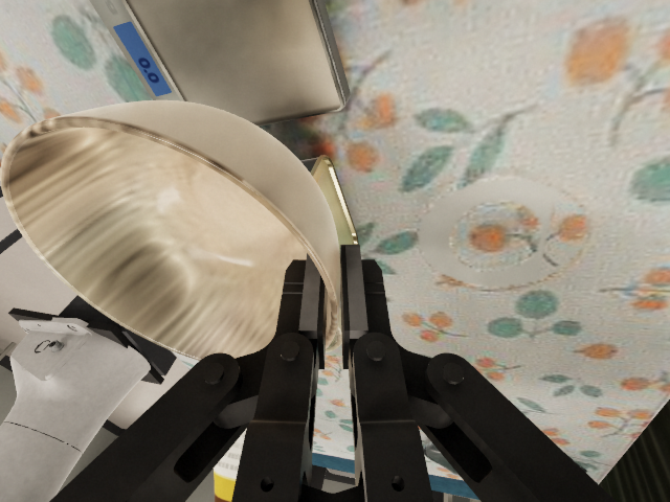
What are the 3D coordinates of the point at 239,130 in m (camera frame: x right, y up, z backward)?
(-0.027, 0.034, -0.101)

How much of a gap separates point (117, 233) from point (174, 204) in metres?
0.027

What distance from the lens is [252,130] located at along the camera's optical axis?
107mm

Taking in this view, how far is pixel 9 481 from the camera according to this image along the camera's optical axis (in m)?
0.425

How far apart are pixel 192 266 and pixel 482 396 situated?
0.481ft

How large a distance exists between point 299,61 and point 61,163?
122 millimetres

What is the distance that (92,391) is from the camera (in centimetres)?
51.2

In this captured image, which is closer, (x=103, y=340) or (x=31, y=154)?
(x=31, y=154)

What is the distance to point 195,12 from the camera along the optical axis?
0.595 feet

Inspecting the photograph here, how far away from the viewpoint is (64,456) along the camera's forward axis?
472 mm

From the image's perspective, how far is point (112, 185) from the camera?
0.481 ft

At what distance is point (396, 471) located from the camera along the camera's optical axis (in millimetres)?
67

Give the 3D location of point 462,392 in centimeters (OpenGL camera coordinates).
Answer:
(3.0, -3.3, -8.3)

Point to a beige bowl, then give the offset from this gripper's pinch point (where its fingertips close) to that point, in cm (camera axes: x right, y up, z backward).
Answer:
[210,203], offset (-5.8, 3.1, -4.0)

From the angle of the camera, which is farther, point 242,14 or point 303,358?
point 242,14

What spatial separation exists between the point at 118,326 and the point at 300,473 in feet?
1.910

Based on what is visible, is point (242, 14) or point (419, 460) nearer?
point (419, 460)

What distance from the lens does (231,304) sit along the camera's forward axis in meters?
0.178
